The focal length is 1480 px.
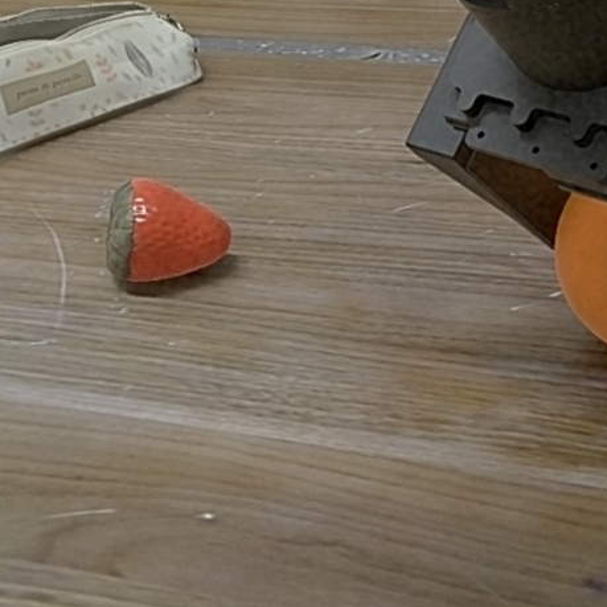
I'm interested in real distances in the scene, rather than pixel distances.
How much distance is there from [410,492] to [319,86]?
0.351m

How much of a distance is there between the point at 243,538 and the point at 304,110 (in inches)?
13.30

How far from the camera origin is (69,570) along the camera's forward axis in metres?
0.447

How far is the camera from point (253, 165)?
2.269 ft

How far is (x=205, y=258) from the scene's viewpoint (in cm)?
59.0

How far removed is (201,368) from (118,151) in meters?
0.208

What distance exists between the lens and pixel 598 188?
432 millimetres

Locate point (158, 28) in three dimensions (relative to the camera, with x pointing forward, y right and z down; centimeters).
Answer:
(78.3, -7.8, -14.7)

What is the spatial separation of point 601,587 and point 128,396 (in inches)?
7.24

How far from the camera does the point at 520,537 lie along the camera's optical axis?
44.7 cm

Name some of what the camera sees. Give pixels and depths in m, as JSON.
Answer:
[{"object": "red toy strawberry", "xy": [135, 238], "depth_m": 0.574}]

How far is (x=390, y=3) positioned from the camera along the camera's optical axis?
0.886 m

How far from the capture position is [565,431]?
0.492 m

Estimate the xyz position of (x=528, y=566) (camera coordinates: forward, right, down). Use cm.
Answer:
(43.6, 6.5, 7.6)

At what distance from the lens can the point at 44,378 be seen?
21.30 inches
